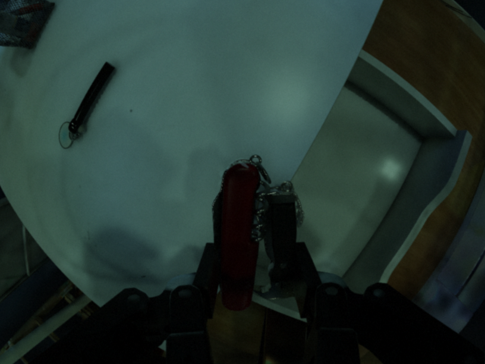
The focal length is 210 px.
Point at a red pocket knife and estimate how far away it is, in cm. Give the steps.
Location: (245, 246)
Opposite edges: (212, 231), (265, 231)
Span in the image = 265 − 212 = 53 px
True span ≈ 2.6 cm
Depth = focal length × true span ÷ span in the image = 210 × 2.6 ÷ 53 = 10.3 cm
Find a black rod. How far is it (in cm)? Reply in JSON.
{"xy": [64, 134], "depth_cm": 15.3}
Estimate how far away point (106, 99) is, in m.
0.145
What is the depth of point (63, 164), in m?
0.160
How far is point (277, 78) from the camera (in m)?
0.130
